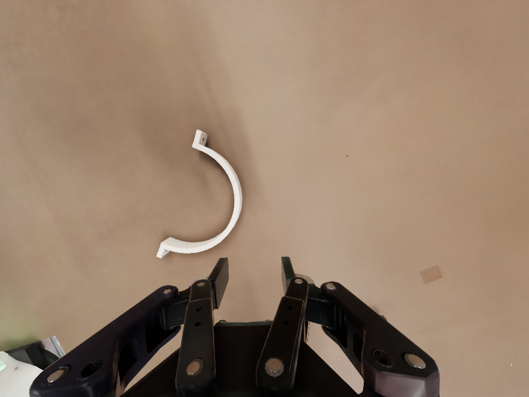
Query: Advance the TCP 5 cm along its approach direction: would it remain short of the white half pipe clamp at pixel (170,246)? Reply YES or NO.
Result: YES
Query: Advance the TCP 7 cm along its approach direction: would it remain short of the spot at pixel (314,5)? Reply YES or NO.
Result: YES
Query: Advance the TCP 20 cm along its approach direction: would it remain short of the spot at pixel (375,242)? Reply YES or NO.
Result: NO
Query: Advance the TCP 6.6 cm along its approach direction: would it remain short of the spot at pixel (445,170)? Reply YES or NO.
Result: YES
